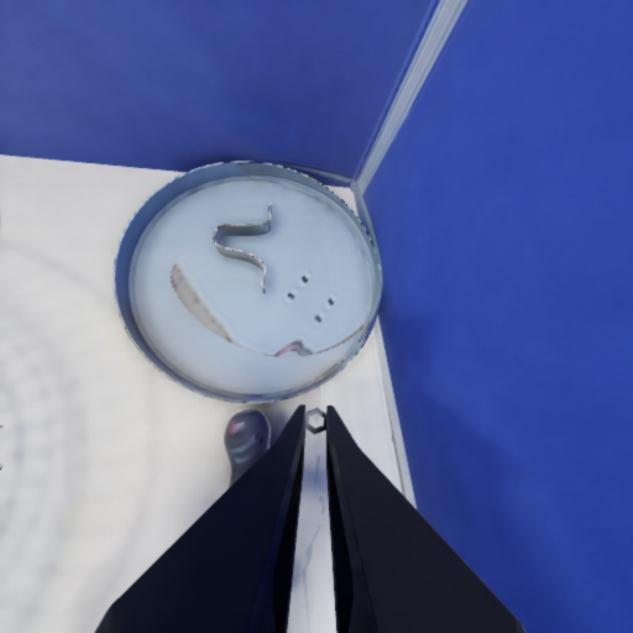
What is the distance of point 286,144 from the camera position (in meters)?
0.170

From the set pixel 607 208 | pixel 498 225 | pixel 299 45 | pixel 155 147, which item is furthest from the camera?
pixel 155 147

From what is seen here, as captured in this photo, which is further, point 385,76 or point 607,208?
point 385,76

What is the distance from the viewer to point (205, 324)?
161 mm

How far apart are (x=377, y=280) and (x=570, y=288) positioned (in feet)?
0.396

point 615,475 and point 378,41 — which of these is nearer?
point 615,475

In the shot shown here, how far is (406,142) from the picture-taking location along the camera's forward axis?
140mm

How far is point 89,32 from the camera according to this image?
10.7 cm

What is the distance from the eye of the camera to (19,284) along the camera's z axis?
0.144 meters

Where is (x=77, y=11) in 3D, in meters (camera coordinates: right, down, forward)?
(-0.114, -0.145, 0.100)

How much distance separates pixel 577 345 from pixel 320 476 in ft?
0.535

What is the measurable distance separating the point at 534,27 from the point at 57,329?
283mm

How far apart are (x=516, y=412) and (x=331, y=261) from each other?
156 mm

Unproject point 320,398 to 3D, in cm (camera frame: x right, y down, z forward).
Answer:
(0.3, 6.6, 16.9)

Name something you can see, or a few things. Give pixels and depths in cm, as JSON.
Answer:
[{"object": "light blue disc", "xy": [173, 317], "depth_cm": 15.7}, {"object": "bent metal bracket", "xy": [218, 236], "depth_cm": 16.8}]

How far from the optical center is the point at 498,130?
88mm

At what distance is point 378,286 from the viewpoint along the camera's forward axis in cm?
18.3

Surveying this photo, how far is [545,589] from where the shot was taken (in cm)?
8.7
